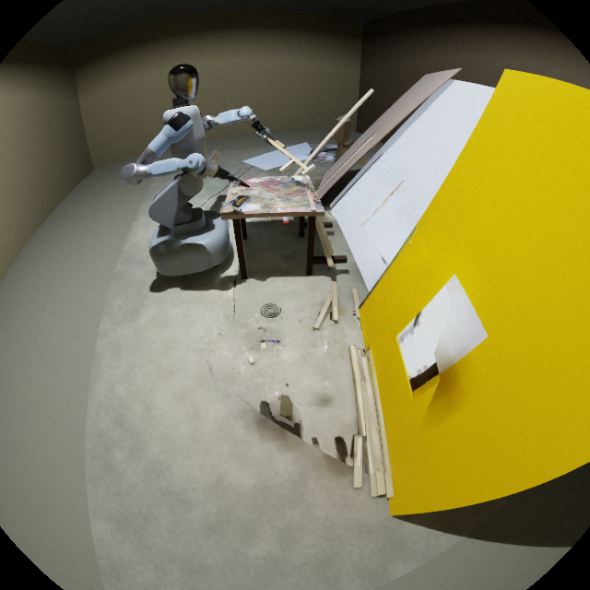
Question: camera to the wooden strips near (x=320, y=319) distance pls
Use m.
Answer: 1.41

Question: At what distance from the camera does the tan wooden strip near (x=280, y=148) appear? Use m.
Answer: 1.52

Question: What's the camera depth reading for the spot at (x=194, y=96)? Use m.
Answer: 1.04

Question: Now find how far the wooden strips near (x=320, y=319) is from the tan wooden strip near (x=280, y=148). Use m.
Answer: 1.13

